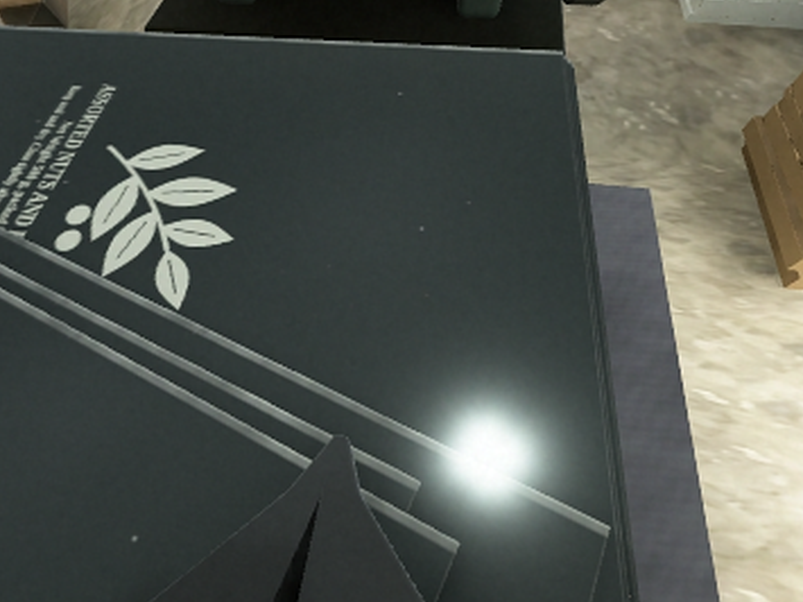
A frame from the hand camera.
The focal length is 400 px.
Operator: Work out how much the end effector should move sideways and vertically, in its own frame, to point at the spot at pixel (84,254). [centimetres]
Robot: 12.2 left, then 3.5 up
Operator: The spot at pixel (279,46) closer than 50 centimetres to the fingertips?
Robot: yes
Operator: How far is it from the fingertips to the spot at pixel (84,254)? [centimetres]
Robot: 15.4
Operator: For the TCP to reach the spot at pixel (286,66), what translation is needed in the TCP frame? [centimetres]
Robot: 4.6 left, then 11.6 up, then 19.3 forward
